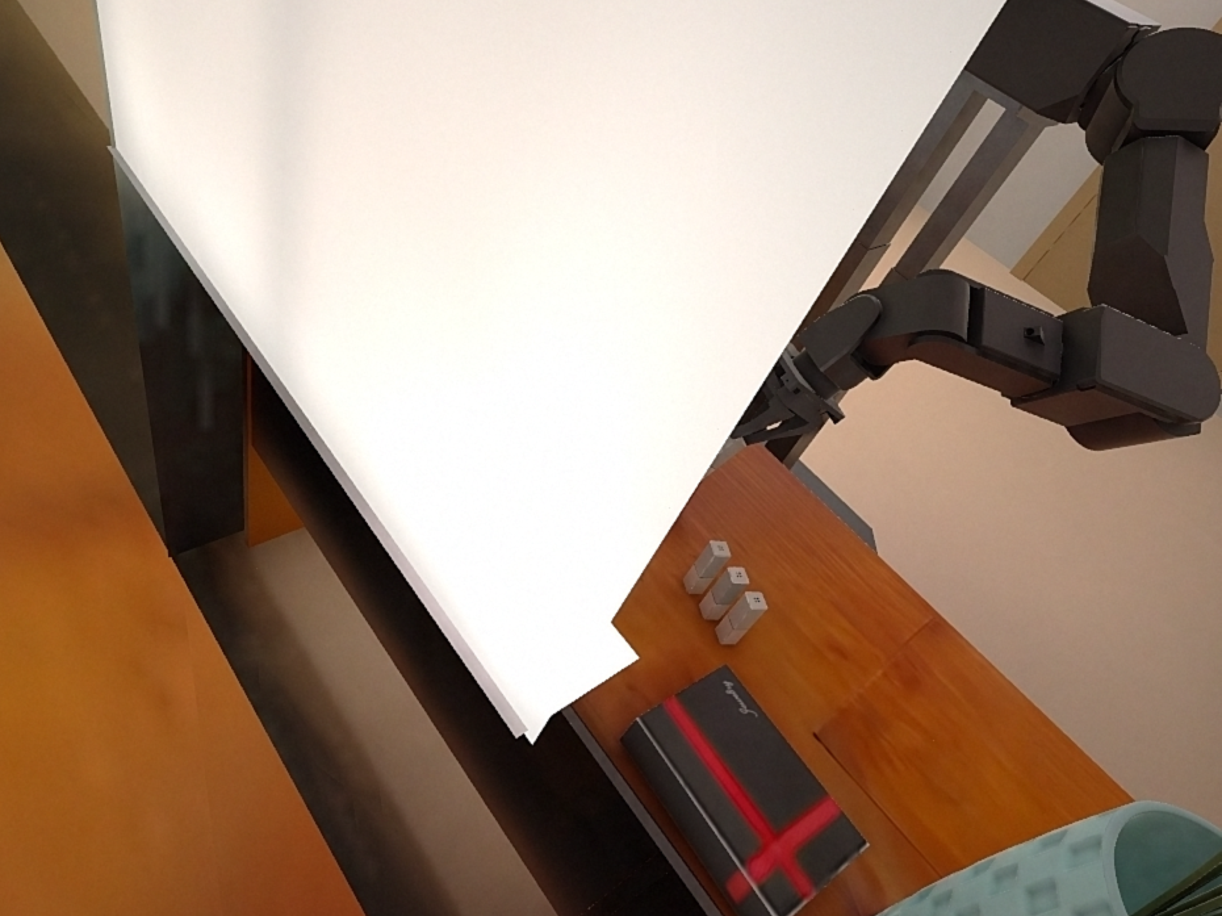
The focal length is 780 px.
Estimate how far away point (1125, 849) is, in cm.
53.9
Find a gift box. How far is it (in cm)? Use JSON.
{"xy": [728, 818], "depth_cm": 69.7}
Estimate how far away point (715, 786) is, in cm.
71.4
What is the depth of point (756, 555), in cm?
99.4
